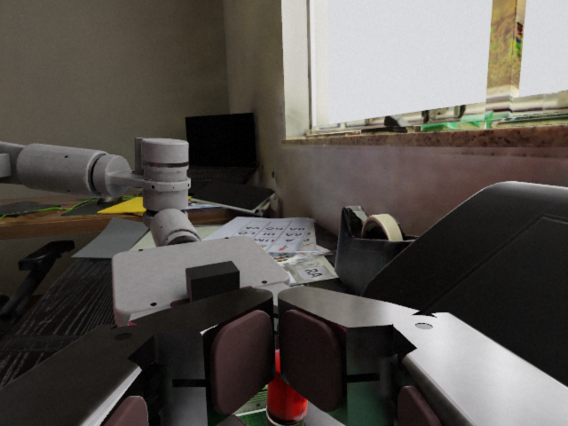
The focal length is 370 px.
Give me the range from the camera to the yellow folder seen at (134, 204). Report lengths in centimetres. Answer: 128.4 centimetres
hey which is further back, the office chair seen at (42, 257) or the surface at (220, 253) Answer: The office chair seen at (42, 257)
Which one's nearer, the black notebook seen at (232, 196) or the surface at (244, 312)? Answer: The surface at (244, 312)
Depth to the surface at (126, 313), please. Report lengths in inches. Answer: 11.2 inches
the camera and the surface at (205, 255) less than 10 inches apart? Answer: No
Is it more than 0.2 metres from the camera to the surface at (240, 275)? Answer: Yes
